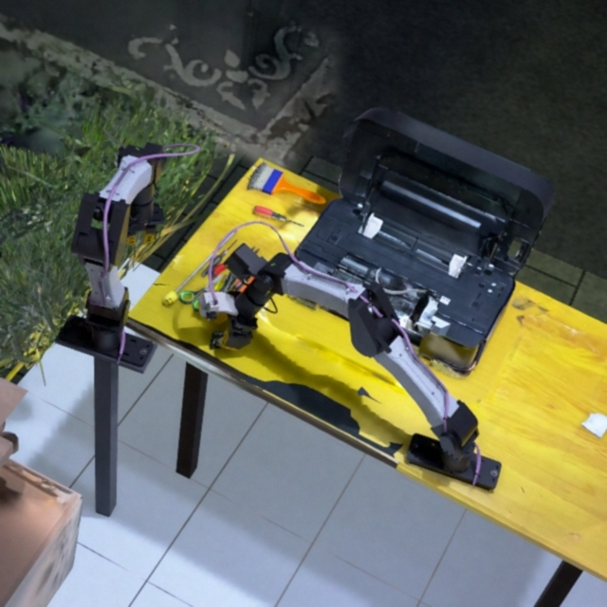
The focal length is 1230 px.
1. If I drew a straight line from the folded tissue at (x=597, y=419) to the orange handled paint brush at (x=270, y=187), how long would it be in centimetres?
97
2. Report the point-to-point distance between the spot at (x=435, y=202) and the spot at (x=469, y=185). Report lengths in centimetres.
8
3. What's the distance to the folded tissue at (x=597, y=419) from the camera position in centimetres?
274
